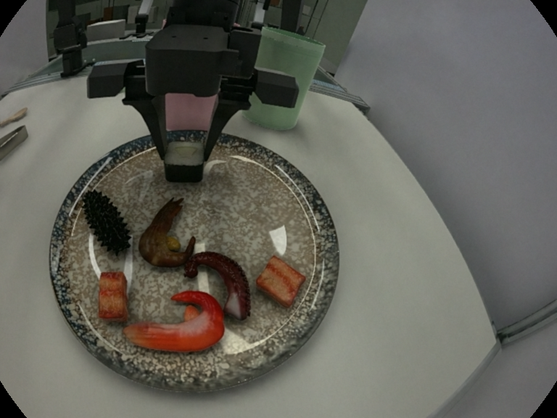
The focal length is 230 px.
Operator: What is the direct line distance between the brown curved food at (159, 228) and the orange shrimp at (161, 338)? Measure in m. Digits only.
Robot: 0.089
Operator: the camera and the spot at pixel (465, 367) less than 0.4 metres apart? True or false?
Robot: True
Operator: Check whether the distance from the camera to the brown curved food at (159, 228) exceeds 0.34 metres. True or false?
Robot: False
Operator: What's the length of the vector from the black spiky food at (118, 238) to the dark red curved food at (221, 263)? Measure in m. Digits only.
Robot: 0.087
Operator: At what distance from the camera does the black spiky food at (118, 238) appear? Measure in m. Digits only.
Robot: 0.147
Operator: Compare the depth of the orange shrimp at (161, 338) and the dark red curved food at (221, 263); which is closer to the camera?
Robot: orange shrimp
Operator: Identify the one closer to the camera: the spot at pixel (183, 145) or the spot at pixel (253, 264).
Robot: spot at pixel (253, 264)
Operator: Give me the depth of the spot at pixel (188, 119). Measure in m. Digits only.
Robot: 0.277
